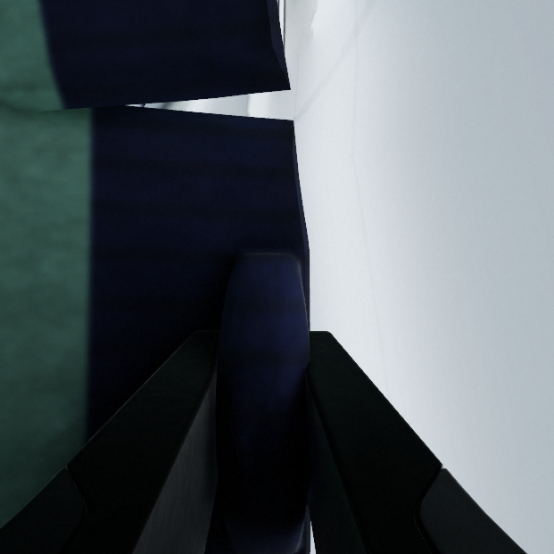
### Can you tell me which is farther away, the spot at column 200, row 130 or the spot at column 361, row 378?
the spot at column 200, row 130

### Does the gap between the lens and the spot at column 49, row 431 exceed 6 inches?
nope

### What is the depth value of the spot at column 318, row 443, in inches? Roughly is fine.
3 inches

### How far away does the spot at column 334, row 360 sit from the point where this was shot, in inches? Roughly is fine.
3 inches

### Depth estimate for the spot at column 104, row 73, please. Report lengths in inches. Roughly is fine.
4 inches

